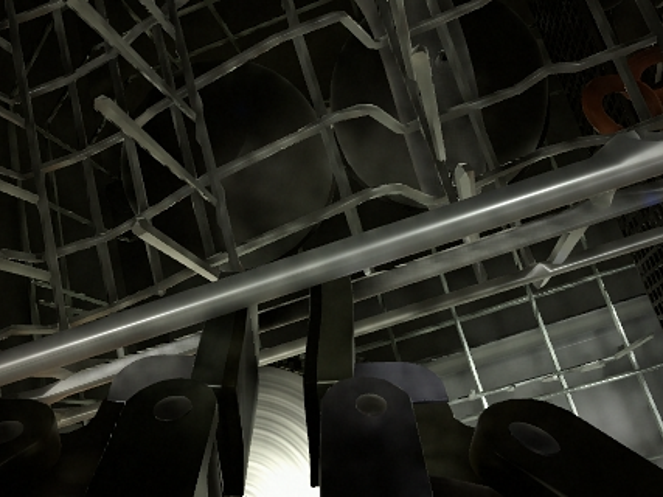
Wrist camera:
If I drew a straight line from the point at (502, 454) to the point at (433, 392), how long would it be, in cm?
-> 2.1 cm.
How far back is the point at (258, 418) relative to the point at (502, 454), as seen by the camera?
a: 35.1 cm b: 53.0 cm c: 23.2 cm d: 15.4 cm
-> a
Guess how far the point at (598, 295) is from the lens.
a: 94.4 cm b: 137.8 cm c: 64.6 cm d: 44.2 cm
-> c
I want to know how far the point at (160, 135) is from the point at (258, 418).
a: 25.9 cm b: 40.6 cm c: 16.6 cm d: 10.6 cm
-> a
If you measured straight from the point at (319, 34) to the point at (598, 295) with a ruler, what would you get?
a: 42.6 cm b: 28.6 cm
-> a
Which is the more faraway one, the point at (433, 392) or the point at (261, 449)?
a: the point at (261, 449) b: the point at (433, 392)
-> a
